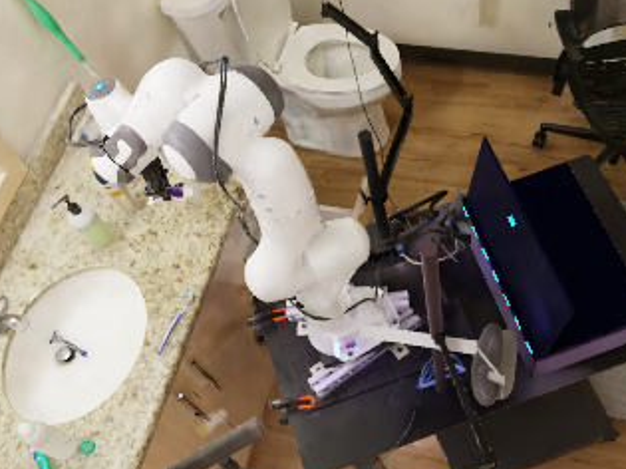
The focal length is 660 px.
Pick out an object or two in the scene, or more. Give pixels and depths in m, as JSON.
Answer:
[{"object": "box", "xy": [613, 338], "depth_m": 1.440}, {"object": "laptop", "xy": [583, 283], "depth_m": 1.460}]

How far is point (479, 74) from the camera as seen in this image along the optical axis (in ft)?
9.924

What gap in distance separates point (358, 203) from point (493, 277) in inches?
20.17

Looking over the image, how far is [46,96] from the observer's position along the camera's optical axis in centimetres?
198.5

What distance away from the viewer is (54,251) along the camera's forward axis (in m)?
1.850

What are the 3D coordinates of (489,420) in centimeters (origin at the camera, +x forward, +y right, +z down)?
(202.2, 57.0, 59.7)

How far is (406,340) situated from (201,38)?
1.563 meters

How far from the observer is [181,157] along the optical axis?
1.072 m

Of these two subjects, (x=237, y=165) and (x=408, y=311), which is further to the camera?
(x=408, y=311)

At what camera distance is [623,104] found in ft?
7.335

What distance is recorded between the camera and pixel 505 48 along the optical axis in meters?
2.902

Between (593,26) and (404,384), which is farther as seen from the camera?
(593,26)

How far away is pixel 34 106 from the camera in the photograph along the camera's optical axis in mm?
1946

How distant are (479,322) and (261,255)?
64.5 centimetres

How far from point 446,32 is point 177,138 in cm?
215.2

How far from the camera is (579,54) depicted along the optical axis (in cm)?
203.7

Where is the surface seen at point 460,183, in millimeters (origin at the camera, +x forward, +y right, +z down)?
(2729, 613, -205)
